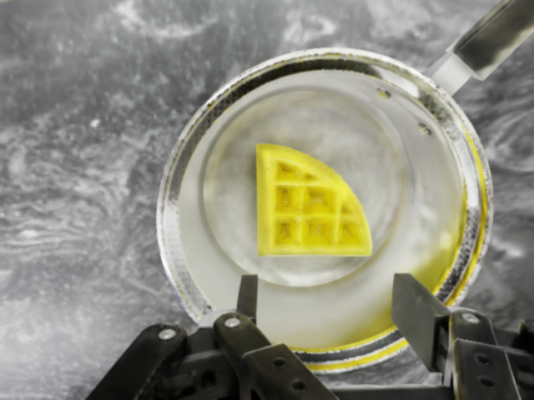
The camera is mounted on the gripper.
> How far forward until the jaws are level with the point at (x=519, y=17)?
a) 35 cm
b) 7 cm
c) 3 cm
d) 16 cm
c
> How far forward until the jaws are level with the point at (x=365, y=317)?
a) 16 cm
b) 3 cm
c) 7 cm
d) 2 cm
c
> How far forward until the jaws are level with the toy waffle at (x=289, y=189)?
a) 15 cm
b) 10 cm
b
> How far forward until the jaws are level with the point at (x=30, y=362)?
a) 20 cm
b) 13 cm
b
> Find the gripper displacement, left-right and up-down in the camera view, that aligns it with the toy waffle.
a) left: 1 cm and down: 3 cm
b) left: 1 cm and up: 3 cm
b
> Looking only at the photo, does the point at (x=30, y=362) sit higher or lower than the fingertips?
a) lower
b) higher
a
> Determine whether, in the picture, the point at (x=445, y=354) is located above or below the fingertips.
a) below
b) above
a
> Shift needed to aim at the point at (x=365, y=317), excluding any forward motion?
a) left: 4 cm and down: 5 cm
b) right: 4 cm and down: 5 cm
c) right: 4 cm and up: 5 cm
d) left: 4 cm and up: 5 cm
b
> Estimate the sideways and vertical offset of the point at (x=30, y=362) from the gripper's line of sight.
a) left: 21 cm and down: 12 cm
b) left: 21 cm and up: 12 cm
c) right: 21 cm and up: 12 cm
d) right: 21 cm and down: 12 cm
a
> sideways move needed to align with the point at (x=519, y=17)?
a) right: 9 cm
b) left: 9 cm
a
